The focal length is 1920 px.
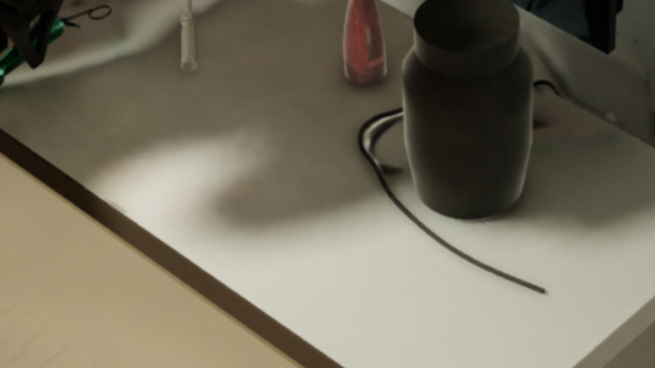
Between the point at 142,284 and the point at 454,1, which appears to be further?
the point at 142,284

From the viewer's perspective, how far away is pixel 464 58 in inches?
57.39

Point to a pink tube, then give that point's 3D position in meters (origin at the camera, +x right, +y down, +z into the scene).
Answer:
(362, 33), at (0.030, -0.130, 1.662)

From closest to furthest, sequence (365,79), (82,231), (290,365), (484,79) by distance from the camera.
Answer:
1. (484,79)
2. (365,79)
3. (290,365)
4. (82,231)

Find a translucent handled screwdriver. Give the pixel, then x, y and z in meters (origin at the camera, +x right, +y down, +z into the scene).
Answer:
(189,49), at (-0.125, -0.122, 1.736)

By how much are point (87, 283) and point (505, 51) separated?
1.239 m

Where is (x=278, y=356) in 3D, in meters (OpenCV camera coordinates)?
(-0.064, 0.223, 2.474)

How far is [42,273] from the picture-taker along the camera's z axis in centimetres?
261.3

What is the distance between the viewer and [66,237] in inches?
104.83

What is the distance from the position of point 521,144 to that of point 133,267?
1169mm

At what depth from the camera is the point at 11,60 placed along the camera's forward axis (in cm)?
173.7

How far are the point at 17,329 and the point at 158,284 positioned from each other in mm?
197

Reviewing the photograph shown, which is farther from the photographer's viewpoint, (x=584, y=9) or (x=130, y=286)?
(x=130, y=286)

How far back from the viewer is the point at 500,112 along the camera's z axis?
1.487 m

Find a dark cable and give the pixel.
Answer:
[512,280]

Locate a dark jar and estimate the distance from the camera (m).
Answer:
(489,151), 1.510 m

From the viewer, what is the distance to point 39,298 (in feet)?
8.455

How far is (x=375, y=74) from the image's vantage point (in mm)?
1701

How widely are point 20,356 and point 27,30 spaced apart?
91.7 centimetres

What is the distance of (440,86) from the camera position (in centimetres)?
148.1

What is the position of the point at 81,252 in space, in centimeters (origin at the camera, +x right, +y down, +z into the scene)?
(-33.9, 9.4, 263.8)
